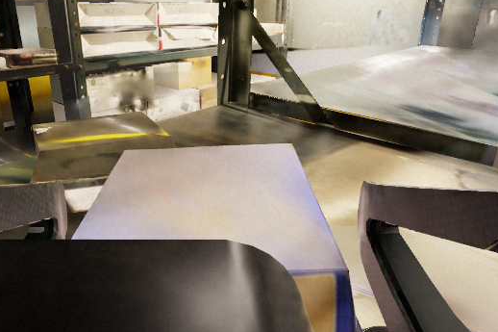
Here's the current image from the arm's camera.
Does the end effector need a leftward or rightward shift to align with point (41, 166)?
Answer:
left
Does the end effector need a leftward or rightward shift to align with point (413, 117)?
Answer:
right
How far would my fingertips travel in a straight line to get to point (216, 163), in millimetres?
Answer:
26 millimetres
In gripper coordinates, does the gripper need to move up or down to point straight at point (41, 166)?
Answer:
down
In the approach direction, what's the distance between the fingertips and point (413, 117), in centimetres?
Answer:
36.5 centimetres
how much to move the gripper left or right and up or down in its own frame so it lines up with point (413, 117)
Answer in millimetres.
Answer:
right 255 millimetres, then down 61 millimetres
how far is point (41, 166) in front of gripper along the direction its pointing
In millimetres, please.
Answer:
133 millimetres
